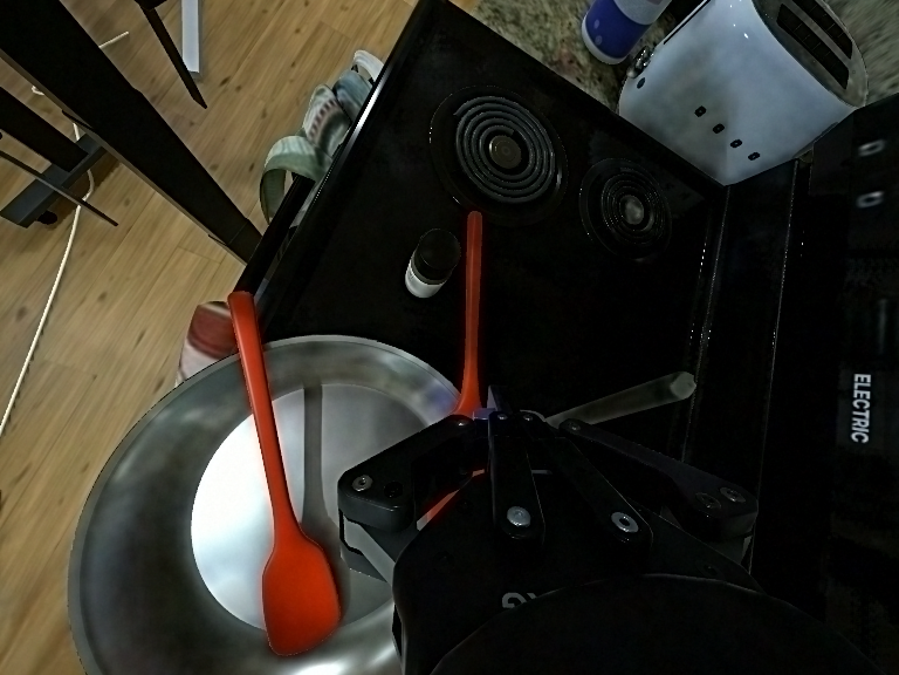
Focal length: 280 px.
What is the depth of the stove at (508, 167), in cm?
37.0
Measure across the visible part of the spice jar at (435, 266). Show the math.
Real size ≈ 4.3 cm
Edges: (412, 254), (451, 274)
Size in the image = √((451 − 412)² + (274 − 254)²) = 44 px
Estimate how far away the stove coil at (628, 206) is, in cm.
43.9
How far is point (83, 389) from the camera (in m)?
0.929
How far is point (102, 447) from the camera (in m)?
0.925
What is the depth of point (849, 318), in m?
0.286
